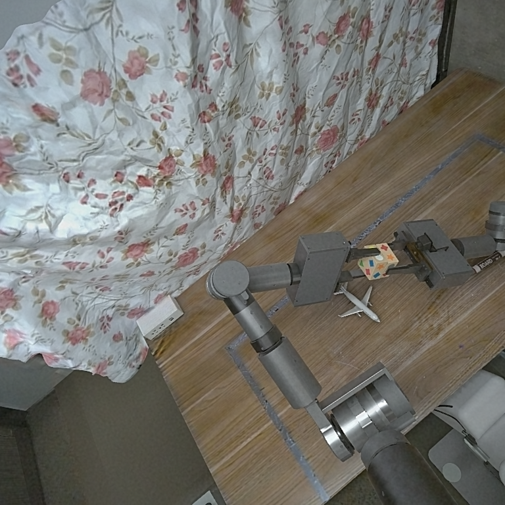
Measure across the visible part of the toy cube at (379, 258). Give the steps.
Physical span ≈ 6.9 cm
Edges: (362, 270), (391, 251)
Span in pixels = √((391 − 362)² + (270 − 251)²) = 35 px
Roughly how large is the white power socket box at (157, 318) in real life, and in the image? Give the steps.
Physical span ≈ 14.6 cm
Edges: (141, 332), (177, 303)
Span in pixels = √((177 − 141)² + (332 − 303)²) = 46 px
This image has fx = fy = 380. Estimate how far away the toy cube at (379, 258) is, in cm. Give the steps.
Distance = focal length × physical span ÷ span in pixels = 380 × 6.9 ÷ 35 = 74.9 cm
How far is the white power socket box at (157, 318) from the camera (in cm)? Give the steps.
Distance = focal length × physical span ÷ span in pixels = 380 × 14.6 ÷ 46 = 120.6 cm
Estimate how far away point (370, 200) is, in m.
1.224
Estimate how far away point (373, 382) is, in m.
0.626
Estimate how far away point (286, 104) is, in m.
1.009
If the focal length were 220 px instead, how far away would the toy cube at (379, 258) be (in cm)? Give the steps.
Distance = focal length × physical span ÷ span in pixels = 220 × 6.9 ÷ 35 = 43.4 cm
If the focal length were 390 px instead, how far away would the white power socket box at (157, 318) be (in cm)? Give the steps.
Distance = focal length × physical span ÷ span in pixels = 390 × 14.6 ÷ 46 = 123.8 cm
